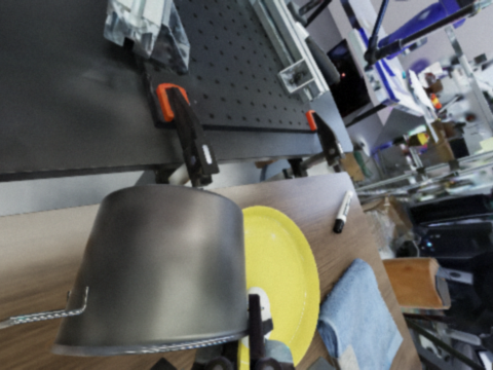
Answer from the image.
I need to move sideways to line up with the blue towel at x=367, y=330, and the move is 0.189 metres right.
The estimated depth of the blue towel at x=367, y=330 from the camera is 0.339 metres.
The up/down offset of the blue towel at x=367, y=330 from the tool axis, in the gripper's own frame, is 0.209 metres down.
